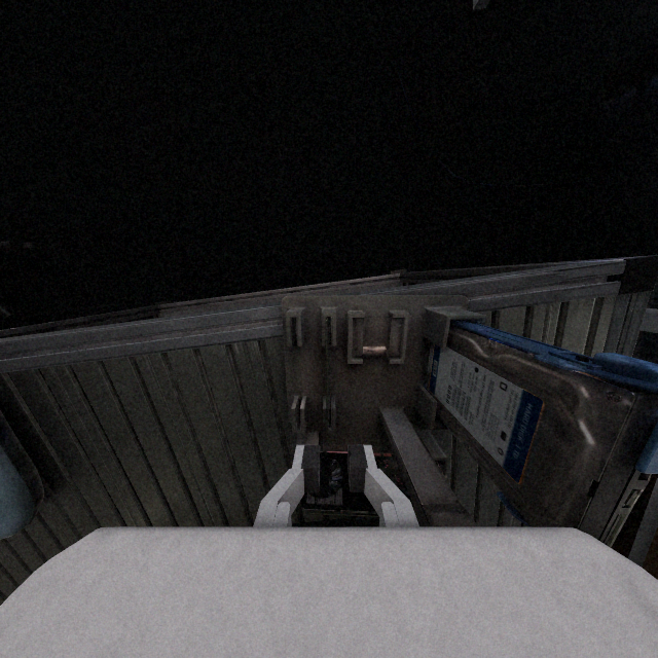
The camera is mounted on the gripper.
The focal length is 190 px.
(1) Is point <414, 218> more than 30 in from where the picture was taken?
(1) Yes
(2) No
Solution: (1)
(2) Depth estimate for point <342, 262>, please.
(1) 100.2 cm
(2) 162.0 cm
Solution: (1)
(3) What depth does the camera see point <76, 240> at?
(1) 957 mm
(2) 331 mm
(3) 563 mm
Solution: (1)
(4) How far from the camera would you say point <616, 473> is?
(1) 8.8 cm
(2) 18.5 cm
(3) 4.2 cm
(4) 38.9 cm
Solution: (1)
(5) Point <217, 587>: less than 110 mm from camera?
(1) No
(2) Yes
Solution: (2)
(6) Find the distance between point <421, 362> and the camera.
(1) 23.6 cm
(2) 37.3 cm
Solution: (1)
